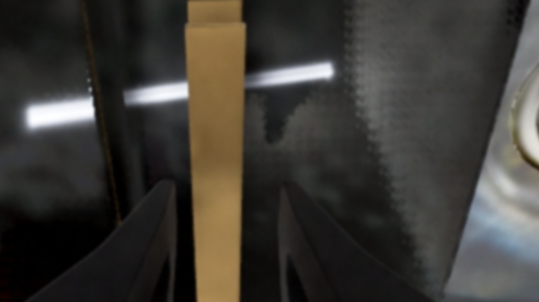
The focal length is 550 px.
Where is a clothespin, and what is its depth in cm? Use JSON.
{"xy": [218, 57], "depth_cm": 9.8}
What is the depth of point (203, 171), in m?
0.113
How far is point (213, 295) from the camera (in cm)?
13.5
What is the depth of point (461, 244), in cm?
37.1
